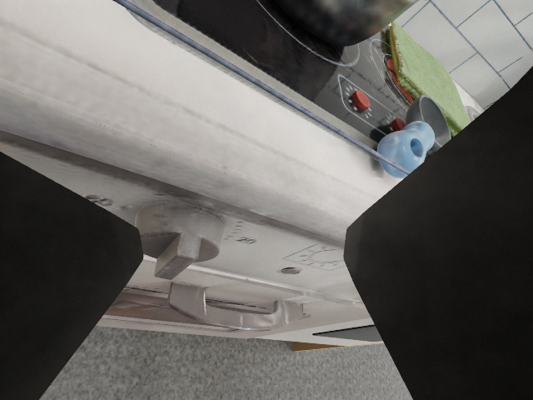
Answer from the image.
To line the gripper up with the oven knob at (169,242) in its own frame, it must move 0.017 m down.
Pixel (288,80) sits 0.080 m from the gripper's fingertips.
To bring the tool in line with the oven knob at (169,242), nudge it left.
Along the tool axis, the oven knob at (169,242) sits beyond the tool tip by 0.029 m.
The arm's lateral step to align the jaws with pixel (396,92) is 0.104 m right.
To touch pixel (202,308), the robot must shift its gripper 0.040 m left, 0.111 m down and 0.090 m forward.
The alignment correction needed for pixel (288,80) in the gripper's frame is 0.018 m right and 0.049 m up.
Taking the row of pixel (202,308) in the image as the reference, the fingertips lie above it.
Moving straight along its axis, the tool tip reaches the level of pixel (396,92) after 0.148 m.
